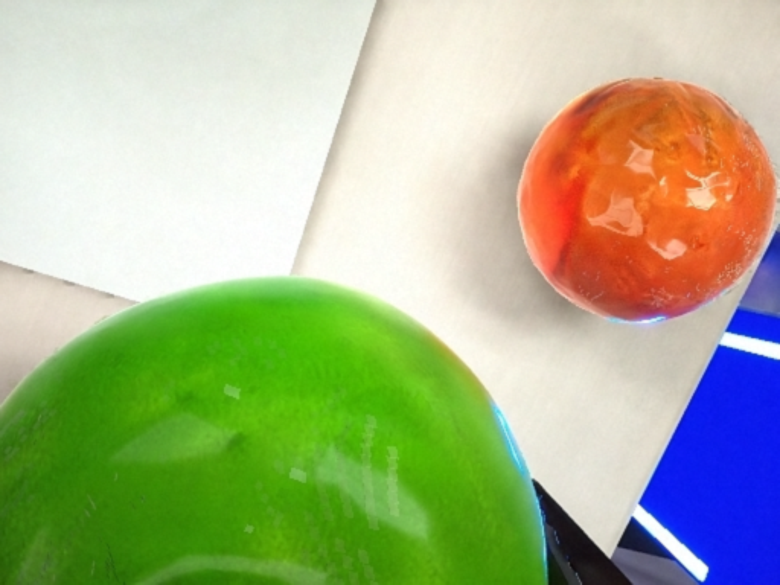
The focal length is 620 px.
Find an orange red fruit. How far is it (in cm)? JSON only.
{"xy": [631, 232], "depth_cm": 16.9}
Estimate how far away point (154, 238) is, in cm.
22.2
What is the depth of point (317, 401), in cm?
6.5
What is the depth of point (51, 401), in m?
0.066
